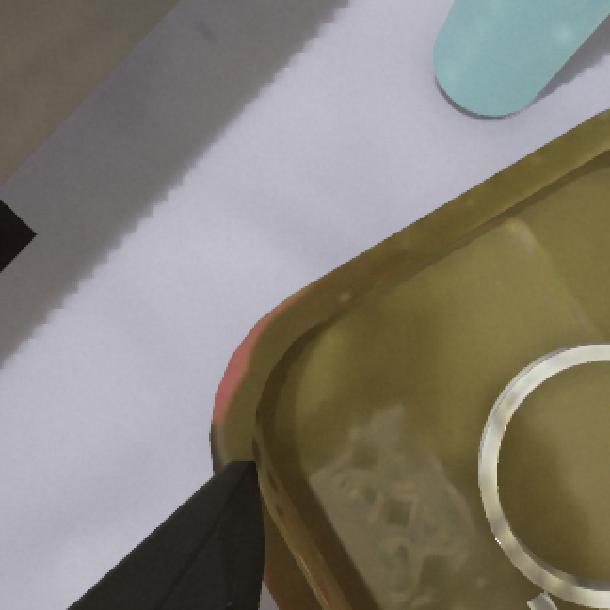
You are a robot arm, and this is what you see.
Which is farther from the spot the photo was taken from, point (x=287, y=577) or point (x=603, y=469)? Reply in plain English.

Seen from the camera, of point (x=287, y=577) and point (x=603, y=469) the further one is point (x=603, y=469).

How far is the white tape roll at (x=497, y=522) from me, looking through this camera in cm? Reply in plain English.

The range from the camera to the white tape roll at (x=497, y=522) is 30.0 centimeters.

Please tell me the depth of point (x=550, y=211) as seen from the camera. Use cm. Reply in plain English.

Measured from the camera, point (x=550, y=211) is 30.3 centimeters away.

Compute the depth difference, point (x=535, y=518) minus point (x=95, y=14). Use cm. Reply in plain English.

The front-to-back separation from point (x=95, y=14) back to point (x=535, y=518) is 12.7 centimeters.

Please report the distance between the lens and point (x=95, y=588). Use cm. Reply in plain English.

The estimated depth of point (x=95, y=588) from the camera is 8.2 centimeters.

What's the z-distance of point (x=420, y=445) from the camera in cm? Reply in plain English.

The camera sees point (x=420, y=445) at a depth of 31.2 centimeters.

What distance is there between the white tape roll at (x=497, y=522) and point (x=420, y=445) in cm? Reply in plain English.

As the crow flies, the white tape roll at (x=497, y=522) to point (x=420, y=445) is 3.4 centimeters.

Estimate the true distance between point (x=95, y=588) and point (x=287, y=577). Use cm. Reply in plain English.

The real-world distance between point (x=95, y=588) and point (x=287, y=577) is approximately 18.9 centimeters.

